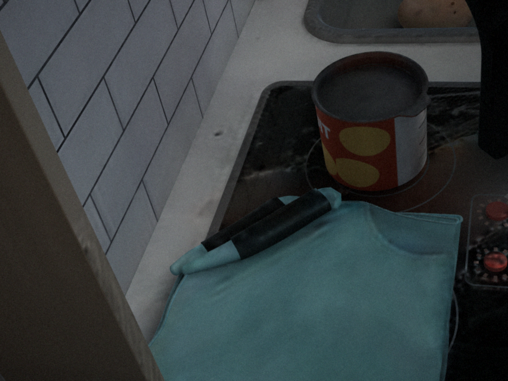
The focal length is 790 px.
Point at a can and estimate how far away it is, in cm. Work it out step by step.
Position in the image: (378, 164)
Edge pixels: (322, 147), (426, 150)
Span in pixels = √((426 − 322)² + (150 − 147)²) = 104 px
Real span ≈ 6.1 cm
Depth = focal length × real span ÷ span in pixels = 790 × 6.1 ÷ 104 = 46.3 cm
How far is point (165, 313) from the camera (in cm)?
40.2
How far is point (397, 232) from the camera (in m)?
0.42
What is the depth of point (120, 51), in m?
0.43
